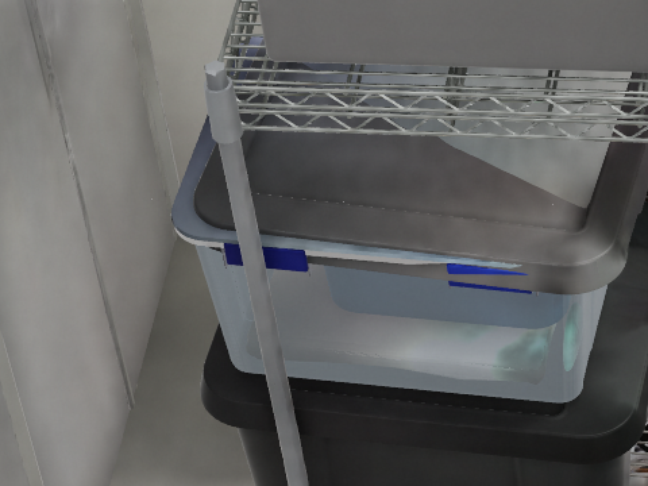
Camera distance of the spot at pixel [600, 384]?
12.9 ft.

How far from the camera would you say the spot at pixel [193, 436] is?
17.6 ft.

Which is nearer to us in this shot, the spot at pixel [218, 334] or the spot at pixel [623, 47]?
The spot at pixel [623, 47].

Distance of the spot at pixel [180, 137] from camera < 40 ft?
Yes.

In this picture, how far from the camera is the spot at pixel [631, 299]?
13.2 ft.

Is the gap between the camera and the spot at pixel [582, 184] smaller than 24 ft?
Yes.

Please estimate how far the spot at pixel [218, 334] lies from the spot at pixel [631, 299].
1.7 ft.

